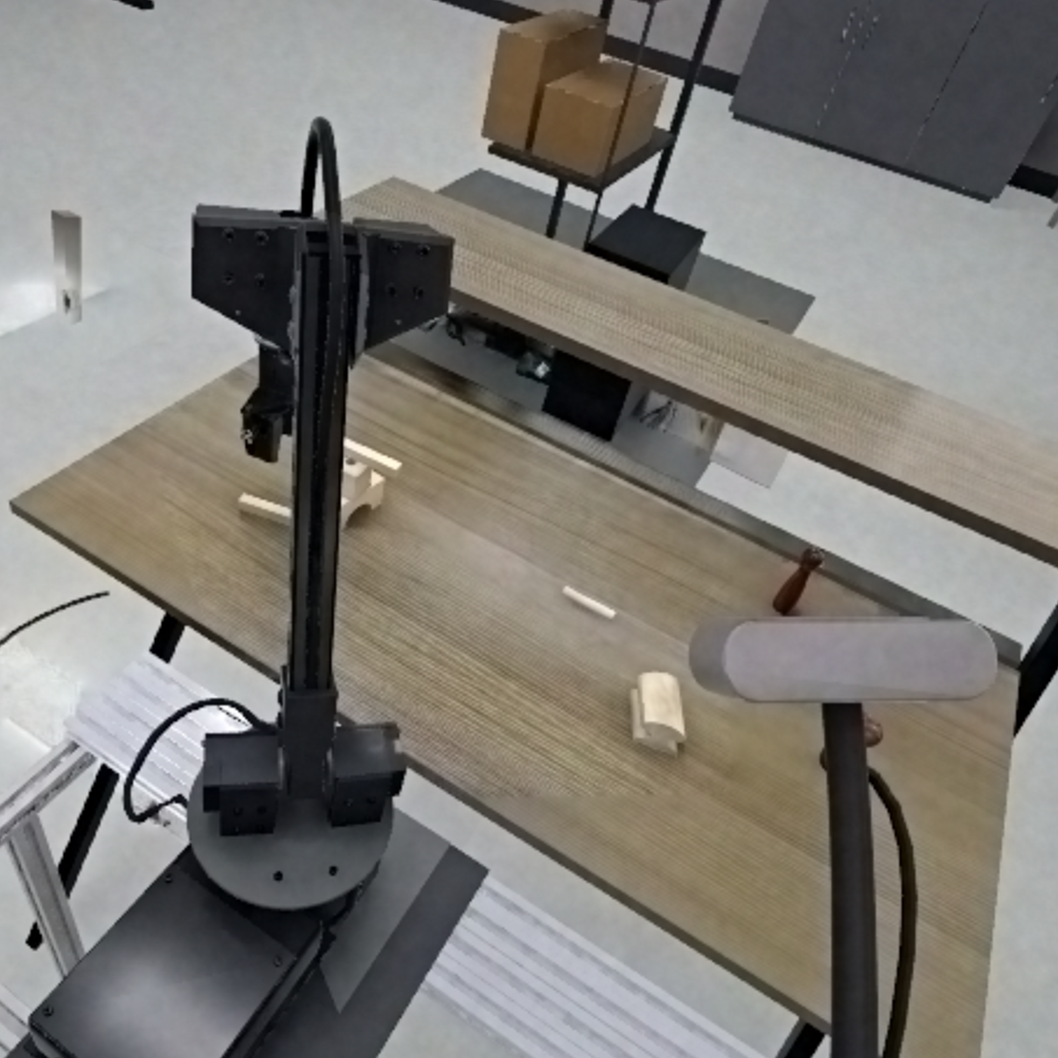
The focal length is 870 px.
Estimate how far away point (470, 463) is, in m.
0.865
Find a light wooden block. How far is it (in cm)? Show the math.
Pixel: (664, 725)
Edges: (651, 672), (661, 751)
Apparent span = sqrt((661 - 651)**2 + (751 - 672)**2) = 80 px
Real span ~ 5.9 cm
Depth = focal length * real span / apparent span = 870 * 5.9 / 80 = 64.2 cm
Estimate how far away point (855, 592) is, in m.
0.825
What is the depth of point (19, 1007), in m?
0.473
